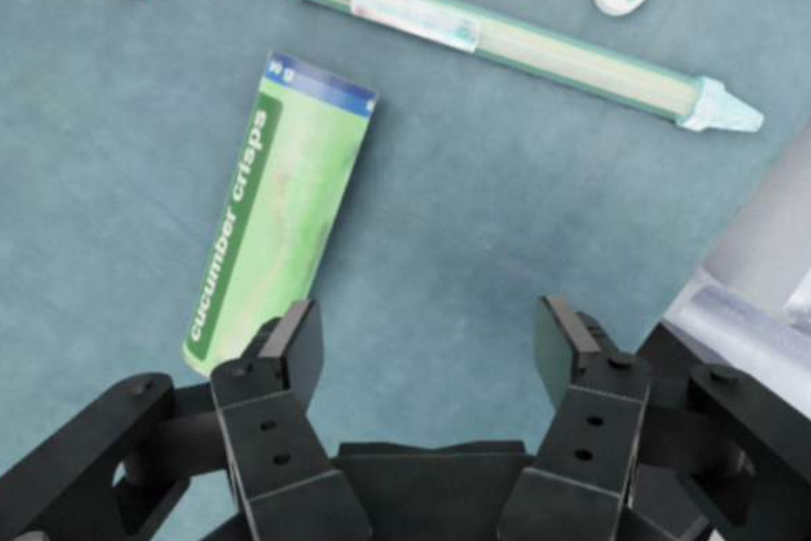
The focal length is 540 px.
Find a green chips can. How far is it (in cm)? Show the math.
Pixel: (260, 262)
Edges: (222, 213), (323, 249)
Apparent size = √((323 - 222)² + (249 - 213)²) = 107 px
Physical size ≈ 6.3 cm
Depth = focal length · physical size / apparent size = 540 · 6.3 / 107 = 31.8 cm
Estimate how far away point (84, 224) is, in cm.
38.8
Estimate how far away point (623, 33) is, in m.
0.335
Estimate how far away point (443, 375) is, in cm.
39.9
